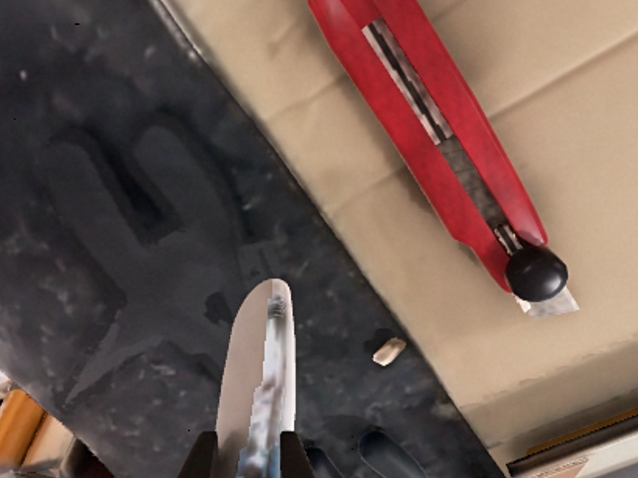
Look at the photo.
The range from the camera to the point at (391, 228) is twenty-one centimetres.
The red utility knife at (433, 148) sits eighteen centimetres from the camera.
From the look of it, the point at (508, 362) is twenty-six centimetres from the camera.
Taking depth into account, the point at (508, 362) and the red utility knife at (433, 148) are thirteen centimetres apart.
The z-distance from the camera to the point at (50, 61) is seventeen centimetres.
